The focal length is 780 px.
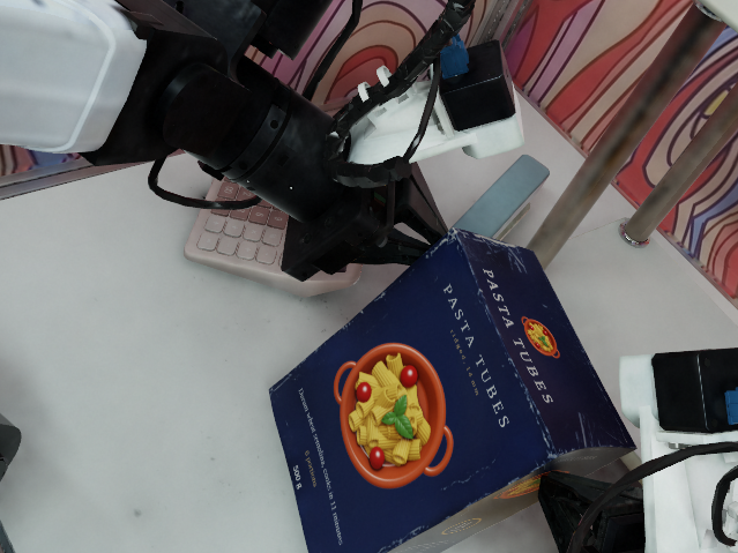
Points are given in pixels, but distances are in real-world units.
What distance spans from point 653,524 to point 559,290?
0.365 m

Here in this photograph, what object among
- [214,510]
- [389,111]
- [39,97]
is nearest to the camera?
[39,97]

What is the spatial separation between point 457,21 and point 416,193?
0.425 ft

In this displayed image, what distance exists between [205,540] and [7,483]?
0.424ft

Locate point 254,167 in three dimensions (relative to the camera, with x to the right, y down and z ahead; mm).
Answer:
(-57, -54, 386)

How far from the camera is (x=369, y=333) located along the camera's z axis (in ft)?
1.590

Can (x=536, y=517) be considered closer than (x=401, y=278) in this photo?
No

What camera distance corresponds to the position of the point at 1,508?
0.474 m

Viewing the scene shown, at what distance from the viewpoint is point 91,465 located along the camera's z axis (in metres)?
0.508

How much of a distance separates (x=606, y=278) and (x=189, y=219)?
1.198ft

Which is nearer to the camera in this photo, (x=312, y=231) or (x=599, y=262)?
(x=312, y=231)

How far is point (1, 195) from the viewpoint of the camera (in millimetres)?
647

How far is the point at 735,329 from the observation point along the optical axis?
69.4cm

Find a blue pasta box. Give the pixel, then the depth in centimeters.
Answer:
(402, 441), 45.1 centimeters

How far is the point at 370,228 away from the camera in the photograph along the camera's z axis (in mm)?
385

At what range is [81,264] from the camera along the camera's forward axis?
603 millimetres

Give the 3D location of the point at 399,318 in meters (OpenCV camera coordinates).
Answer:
(0.018, 0.025, 0.467)

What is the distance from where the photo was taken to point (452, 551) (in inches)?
21.64
